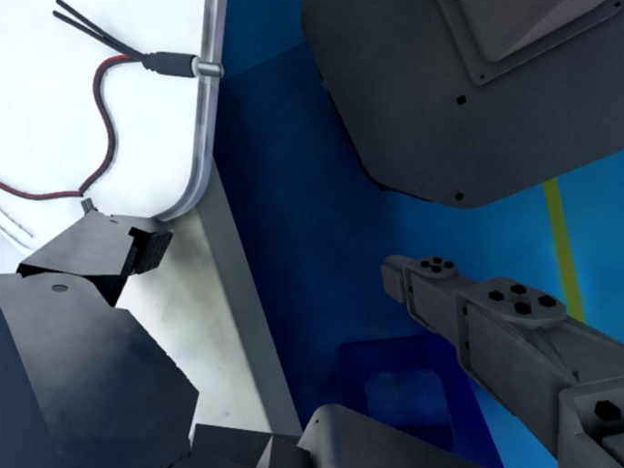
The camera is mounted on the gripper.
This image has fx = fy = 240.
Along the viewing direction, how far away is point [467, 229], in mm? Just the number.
771
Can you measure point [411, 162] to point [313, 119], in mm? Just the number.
503
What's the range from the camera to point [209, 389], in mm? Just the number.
156
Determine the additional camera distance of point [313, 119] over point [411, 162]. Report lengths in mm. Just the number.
397
